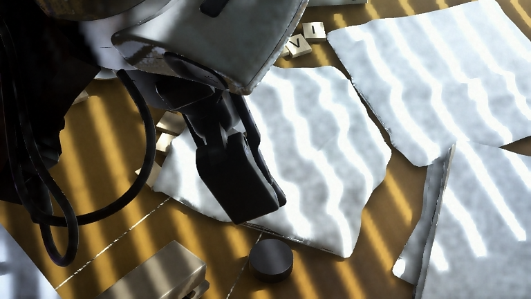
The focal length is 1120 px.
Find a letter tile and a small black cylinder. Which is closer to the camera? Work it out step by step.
Letter tile: at (312, 30), depth: about 94.5 cm
Small black cylinder: at (274, 263), depth: about 77.4 cm
Comparison: 77.4 < 94.5
Closer: small black cylinder
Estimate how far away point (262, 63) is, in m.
0.505
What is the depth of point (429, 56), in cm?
92.9
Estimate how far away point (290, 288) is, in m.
0.774
